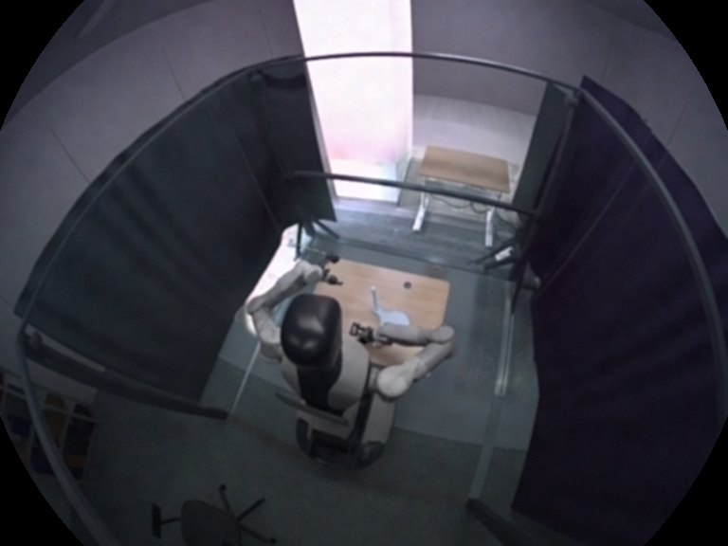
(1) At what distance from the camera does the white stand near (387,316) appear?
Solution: 1.53 meters
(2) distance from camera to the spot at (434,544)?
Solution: 1.17 meters
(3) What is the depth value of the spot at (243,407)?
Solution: 1.88 meters
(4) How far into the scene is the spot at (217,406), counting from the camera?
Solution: 1.88 meters
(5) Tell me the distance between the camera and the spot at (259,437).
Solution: 1.72 meters
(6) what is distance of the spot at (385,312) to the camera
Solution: 1.55 meters
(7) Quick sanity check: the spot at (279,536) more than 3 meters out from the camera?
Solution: no
